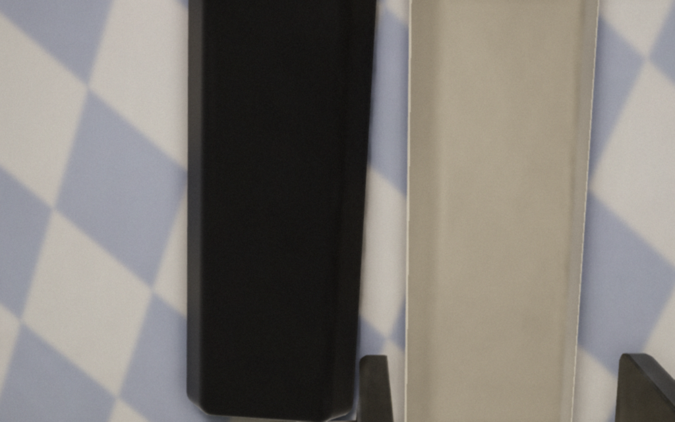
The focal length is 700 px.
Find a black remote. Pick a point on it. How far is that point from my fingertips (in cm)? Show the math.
Where the fingertips would meet: at (499, 386), depth ≈ 16.4 cm
Black remote: at (290, 184), depth ≈ 16.6 cm
Forward = object depth - fingertip depth = 16.6 - 16.4 = 0.2 cm
Right of the fingertips ≈ -4.9 cm
Down from the fingertips ≈ -4.7 cm
Total distance = sqrt(forward^2 + right^2 + down^2) = sqrt(0.2^2 + (-4.9)^2 + (-4.7)^2) = 6.8 cm
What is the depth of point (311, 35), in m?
0.159
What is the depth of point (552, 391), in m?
0.173
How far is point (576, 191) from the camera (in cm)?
16.6
